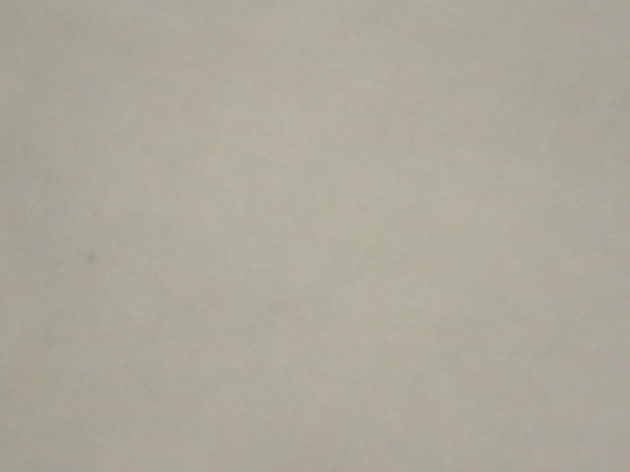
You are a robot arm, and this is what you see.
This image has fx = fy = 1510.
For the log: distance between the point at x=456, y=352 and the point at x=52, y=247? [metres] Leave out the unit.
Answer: 0.077
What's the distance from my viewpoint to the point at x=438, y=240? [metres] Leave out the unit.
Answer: 0.282
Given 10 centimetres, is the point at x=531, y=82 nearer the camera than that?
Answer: nope
